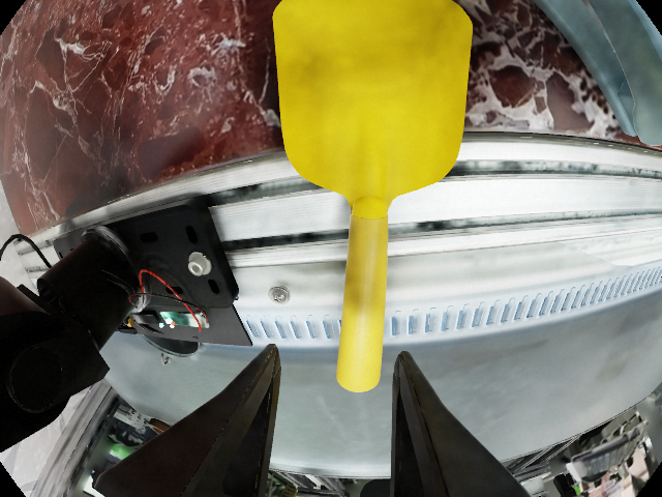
How far from the camera would you say the yellow shovel at x=353, y=106 is? I need it in inches. Round it. Return JSON. Answer: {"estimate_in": 4}
what depth is point x=193, y=62 at
I need it in inches. Round it. Return JSON. Answer: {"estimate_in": 4}
Tell me the distance from the viewpoint to point x=182, y=263. I need it in inches. Round it. Return JSON. Answer: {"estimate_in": 6}
What's the camera depth reading for point x=61, y=385? I need it in inches. Round it. Return JSON. Answer: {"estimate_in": 3}
Point x=218, y=128 and point x=328, y=391: which is further from the camera? Return JSON. Answer: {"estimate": "point x=328, y=391"}
Range to point x=136, y=317? I need it in inches. Round it. Return JSON. Answer: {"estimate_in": 7}
What distance separates point x=510, y=108 from the camera? I need it in inches. Round it. Return JSON. Answer: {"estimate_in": 4}
